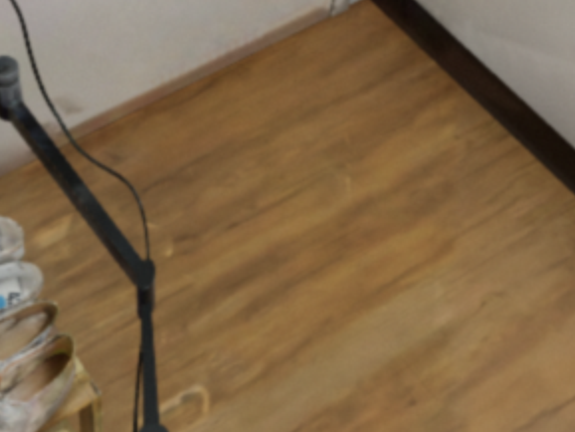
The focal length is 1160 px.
The spot at x=46, y=261 sits 2.31 metres from the camera.
From the lens, the pale shoe seen at x=30, y=381 is about 1.66 metres away.
From the lens, the spot at x=295, y=373 is about 2.24 metres away.
The direct distance between the pale shoe seen at x=30, y=381 and the spot at x=295, y=373 works out to 0.69 metres.
The vector from the spot at x=502, y=241 to the spot at x=241, y=391 has a length of 0.65 metres.
The camera is separated from the spot at x=241, y=391 by 2.20 metres.
